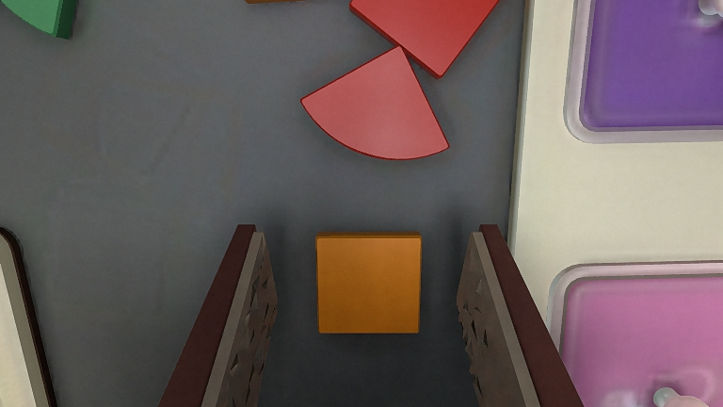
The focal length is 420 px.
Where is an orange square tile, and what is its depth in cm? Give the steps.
Location: (388, 266)
Edges: (316, 282), (420, 282)
Size in pixels = 420 - 316 = 104 px
Physical size ≈ 2.6 cm
Depth = focal length × physical size / size in pixels = 420 × 2.6 / 104 = 10.5 cm
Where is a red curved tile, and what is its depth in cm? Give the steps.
Location: (397, 104)
Edges: (336, 140), (425, 95)
Size in pixels = √((425 - 336)² + (140 - 95)²) = 100 px
Physical size ≈ 2.3 cm
Depth = focal length × physical size / size in pixels = 420 × 2.3 / 100 = 9.7 cm
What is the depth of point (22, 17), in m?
0.091
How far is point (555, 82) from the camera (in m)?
0.093
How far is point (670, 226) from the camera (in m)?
0.100
